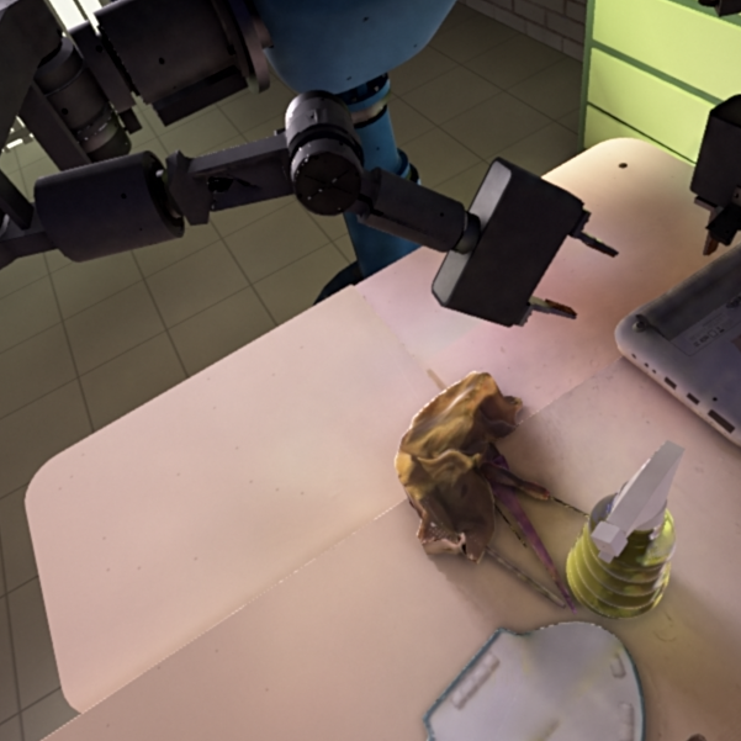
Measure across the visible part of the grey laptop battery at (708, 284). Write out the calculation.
Actual size ≈ 4.7 cm
Opposite edges: (700, 271), (722, 304)
Apparent size = √((722 - 700)² + (304 - 271)²) = 40 px
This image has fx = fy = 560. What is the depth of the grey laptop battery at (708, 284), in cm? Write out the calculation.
Depth = focal length · actual size / apparent size = 560 · 4.7 / 40 = 65.8 cm
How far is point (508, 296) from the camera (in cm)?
55.3
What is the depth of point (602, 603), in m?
0.473
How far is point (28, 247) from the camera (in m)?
0.478
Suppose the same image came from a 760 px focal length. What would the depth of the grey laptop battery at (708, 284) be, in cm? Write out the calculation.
Depth = focal length · actual size / apparent size = 760 · 4.7 / 40 = 89.3 cm
